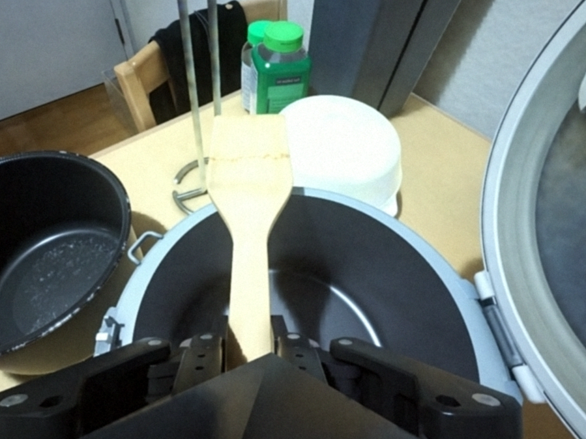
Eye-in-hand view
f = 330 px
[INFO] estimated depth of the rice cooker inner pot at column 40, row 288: 40 cm
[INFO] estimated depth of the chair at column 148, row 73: 59 cm
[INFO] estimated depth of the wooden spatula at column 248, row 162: 23 cm
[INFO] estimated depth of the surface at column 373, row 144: 43 cm
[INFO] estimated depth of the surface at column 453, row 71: 70 cm
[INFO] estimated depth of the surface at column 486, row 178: 26 cm
